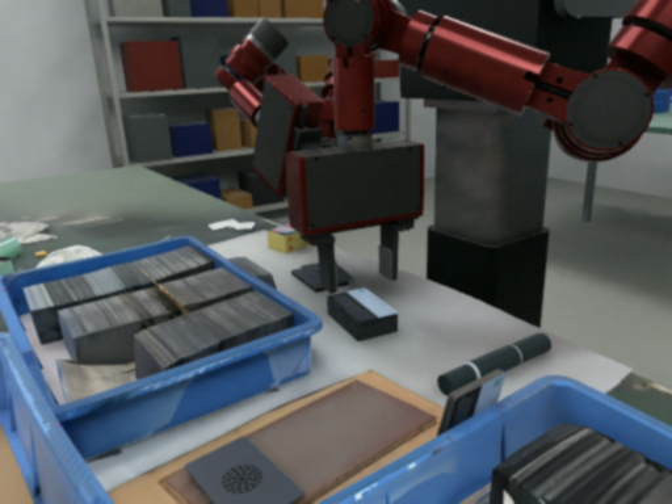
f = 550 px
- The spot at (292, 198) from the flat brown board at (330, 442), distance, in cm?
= 26.1
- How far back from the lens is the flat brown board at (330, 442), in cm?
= 44.6
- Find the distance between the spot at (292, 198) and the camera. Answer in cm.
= 59.1
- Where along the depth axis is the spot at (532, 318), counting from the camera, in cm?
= 102.2
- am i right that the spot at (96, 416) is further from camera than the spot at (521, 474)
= Yes
